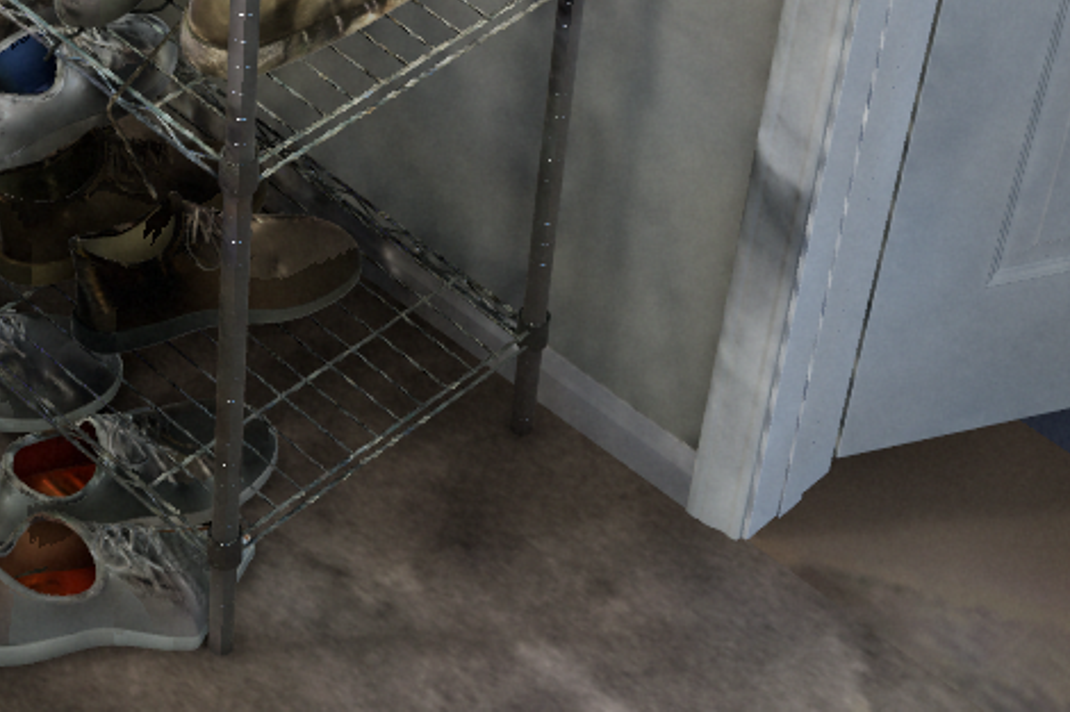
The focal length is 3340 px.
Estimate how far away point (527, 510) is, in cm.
303.9
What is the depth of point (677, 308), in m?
2.954
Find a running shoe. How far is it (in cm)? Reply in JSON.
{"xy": [23, 613], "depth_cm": 281.6}
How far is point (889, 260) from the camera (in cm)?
293.8
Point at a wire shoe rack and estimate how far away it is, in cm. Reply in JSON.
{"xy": [563, 64], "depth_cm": 280.0}
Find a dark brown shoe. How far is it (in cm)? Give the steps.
Position in the image: (137, 292)
Edges: (145, 213), (148, 345)
Span in the image = √((148 - 145)² + (345 - 213)²) = 132 px
Physical span ≈ 11.6 cm
Depth = focal length · physical span / span in the image = 3340 · 11.6 / 132 = 293.5 cm
